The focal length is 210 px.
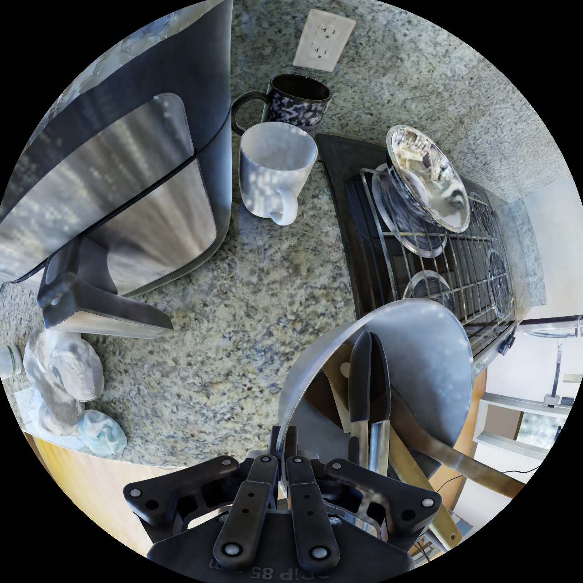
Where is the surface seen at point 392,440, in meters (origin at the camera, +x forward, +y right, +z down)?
(0.146, 0.095, 0.140)

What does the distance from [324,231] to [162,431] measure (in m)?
0.411

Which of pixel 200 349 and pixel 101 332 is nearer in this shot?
pixel 101 332

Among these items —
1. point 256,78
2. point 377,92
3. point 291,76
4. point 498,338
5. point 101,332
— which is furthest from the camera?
point 498,338

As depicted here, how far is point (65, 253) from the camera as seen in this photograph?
65 mm

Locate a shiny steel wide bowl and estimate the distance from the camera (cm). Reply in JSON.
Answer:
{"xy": [435, 176], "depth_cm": 35.1}

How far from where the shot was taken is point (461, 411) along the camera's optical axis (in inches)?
5.46

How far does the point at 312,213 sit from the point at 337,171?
0.105 meters

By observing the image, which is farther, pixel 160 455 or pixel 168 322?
pixel 160 455

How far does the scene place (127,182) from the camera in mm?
71

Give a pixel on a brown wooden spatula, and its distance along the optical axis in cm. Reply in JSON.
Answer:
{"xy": [431, 446], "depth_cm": 13.2}

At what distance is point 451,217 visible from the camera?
332mm

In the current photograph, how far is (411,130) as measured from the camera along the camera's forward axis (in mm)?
293

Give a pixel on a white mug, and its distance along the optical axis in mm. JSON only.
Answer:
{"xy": [273, 148], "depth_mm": 245}

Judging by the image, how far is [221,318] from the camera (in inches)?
10.77

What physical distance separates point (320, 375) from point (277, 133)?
30.5 centimetres

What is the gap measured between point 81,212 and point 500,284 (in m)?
0.875

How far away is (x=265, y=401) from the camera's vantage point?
271 mm

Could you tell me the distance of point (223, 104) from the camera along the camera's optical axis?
0.089m

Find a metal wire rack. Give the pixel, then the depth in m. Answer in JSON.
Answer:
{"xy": [377, 221], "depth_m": 0.316}

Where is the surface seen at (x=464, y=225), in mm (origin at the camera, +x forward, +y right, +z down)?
(287, 328, -126)
